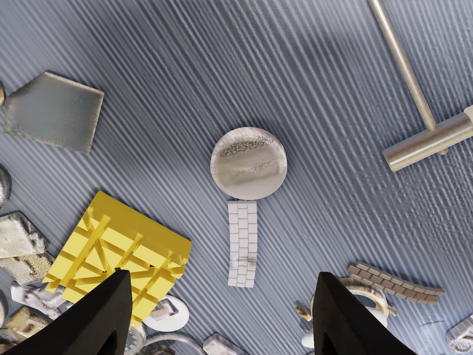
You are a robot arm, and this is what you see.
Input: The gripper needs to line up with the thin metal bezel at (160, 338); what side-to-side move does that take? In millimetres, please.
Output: left 40 millimeters
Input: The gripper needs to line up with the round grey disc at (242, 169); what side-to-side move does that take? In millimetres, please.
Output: right 4 millimeters
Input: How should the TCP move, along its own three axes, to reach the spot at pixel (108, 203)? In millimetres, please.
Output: left 56 millimeters; down 25 millimeters; forward 78 millimeters
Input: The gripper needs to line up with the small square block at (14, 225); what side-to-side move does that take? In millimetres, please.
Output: left 102 millimeters
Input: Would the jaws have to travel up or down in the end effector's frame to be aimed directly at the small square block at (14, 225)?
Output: down
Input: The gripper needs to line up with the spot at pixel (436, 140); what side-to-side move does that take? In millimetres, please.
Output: right 79 millimeters
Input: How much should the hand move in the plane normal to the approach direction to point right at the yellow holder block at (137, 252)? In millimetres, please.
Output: left 42 millimeters; down 41 millimeters
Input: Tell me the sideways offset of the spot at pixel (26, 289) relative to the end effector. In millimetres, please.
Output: left 108 millimeters
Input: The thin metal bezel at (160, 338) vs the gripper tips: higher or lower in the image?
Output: lower
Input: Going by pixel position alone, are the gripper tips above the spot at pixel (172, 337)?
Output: yes
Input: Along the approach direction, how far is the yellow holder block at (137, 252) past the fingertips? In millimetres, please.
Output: 63 millimeters
